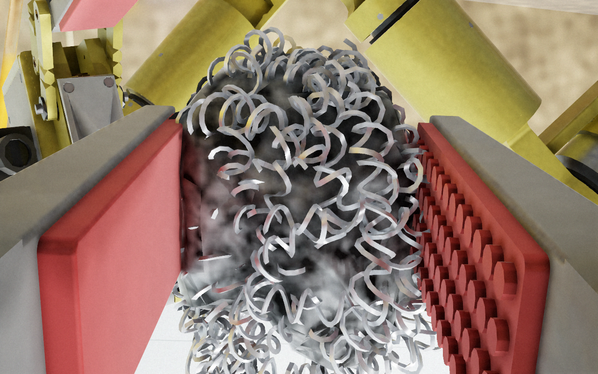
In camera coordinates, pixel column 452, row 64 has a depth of 0.52 m.
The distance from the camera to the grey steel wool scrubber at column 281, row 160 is 0.09 m.
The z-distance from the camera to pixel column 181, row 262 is 0.10 m.
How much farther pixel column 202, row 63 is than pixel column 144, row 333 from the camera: 0.47 m.
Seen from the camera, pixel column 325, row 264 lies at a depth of 0.09 m.
